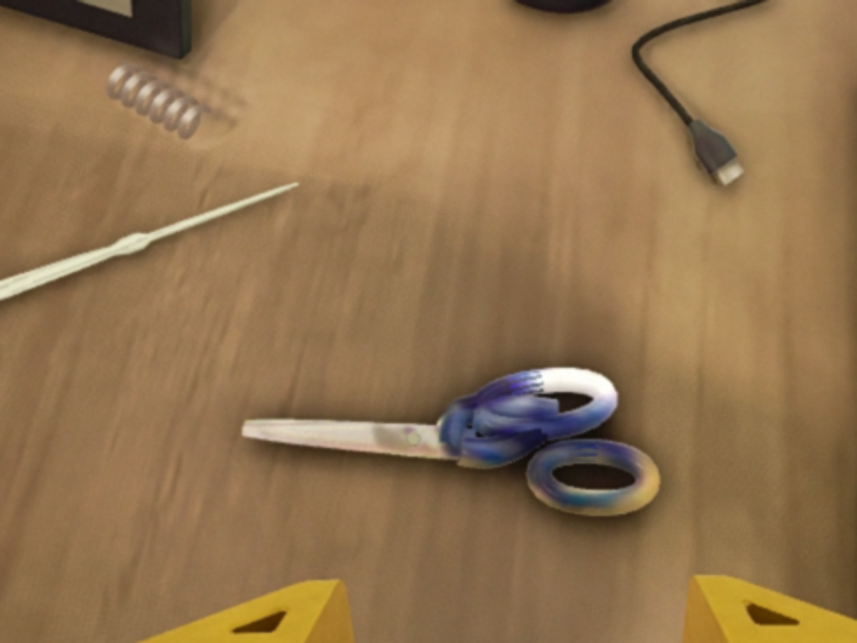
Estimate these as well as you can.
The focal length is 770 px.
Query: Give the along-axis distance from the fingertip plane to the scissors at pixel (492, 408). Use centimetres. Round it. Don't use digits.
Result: fourteen centimetres
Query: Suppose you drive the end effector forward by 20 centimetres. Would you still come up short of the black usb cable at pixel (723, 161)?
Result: yes
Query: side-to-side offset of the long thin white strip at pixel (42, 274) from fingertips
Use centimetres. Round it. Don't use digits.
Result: left: fifteen centimetres
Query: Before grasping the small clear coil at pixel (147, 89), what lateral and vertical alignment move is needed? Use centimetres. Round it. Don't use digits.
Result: left: thirteen centimetres; up: two centimetres
